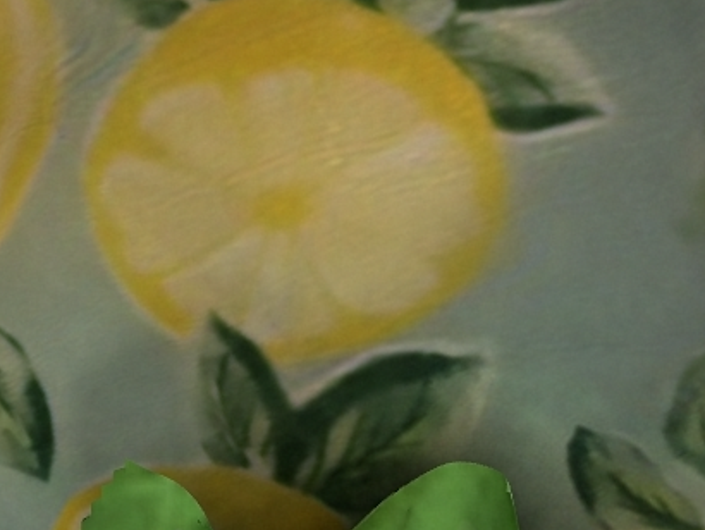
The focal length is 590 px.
Q1. What distance is the spot at (x=50, y=169) from the camera at in cm?
A1. Approx. 12.0 cm

Q2. How far off is the spot at (x=358, y=248) from whoever took this picture in cm?
A2. Approx. 11.7 cm

Q3. Tell me the distance from the viewpoint to the spot at (x=19, y=224). Give it in cm.
A3. Approx. 12.2 cm

Q4. How far away from the viewer does the spot at (x=649, y=517) sit in cm?
A4. Approx. 11.7 cm

Q5. The spot at (x=425, y=59) — depth in cm?
A5. Approx. 11.3 cm

Q6. How far does the spot at (x=642, y=245) lie from the point of view of this shot in cm?
A6. Approx. 11.2 cm

Q7. What's the camera's distance to the spot at (x=685, y=317) in cm?
A7. Approx. 11.2 cm

